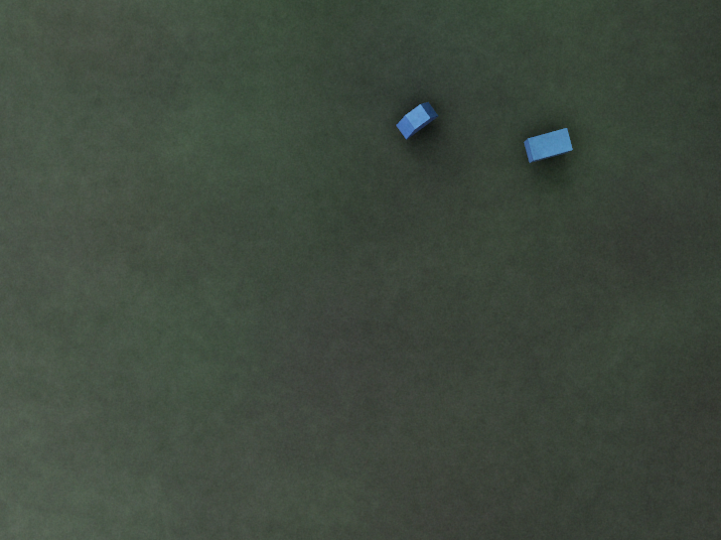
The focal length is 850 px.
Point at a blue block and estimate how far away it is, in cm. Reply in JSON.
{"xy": [541, 150], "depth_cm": 44.4}
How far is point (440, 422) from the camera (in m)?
0.48
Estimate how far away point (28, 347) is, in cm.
47.8
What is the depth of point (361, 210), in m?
0.47
